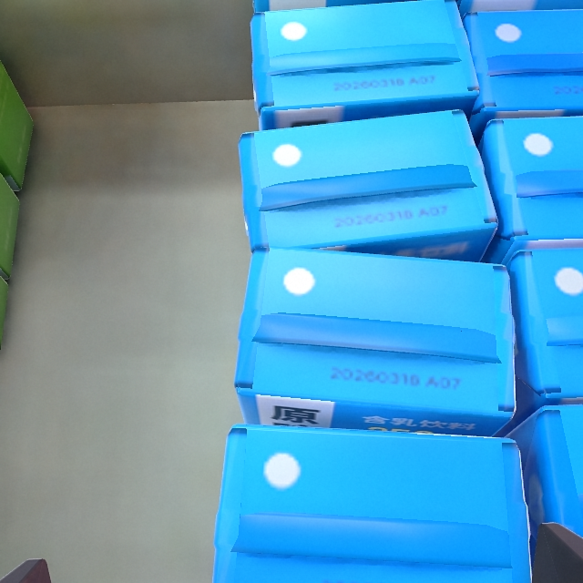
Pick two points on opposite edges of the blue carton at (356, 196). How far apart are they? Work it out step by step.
True size ≈ 6.4 cm
Edge pixels: (243, 209), (487, 183)
Apparent size = √((487 - 243)² + (209 - 183)²) = 245 px
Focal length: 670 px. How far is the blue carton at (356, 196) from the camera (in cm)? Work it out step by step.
Depth = focal length × true size / apparent size = 670 × 6.4 / 245 = 17.5 cm
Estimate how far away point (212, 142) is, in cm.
31.3
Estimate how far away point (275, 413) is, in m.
0.162
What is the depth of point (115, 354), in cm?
26.8
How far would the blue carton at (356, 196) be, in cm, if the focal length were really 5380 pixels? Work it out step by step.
Depth = focal length × true size / apparent size = 5380 × 6.4 / 245 = 140.5 cm
